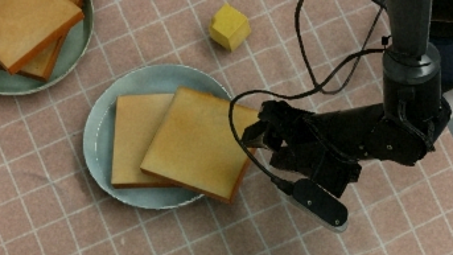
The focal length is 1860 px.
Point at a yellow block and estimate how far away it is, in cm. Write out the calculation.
Location: (230, 37)
Endpoints: (214, 15), (244, 39)
Apparent span = √((244 - 214)² + (39 - 15)²) = 38 px
True span ≈ 4.5 cm
Depth = focal length · true span / apparent span = 1860 · 4.5 / 38 = 220.3 cm
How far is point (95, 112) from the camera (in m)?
2.134
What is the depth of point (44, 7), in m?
2.166
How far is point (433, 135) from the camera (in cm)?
186.0
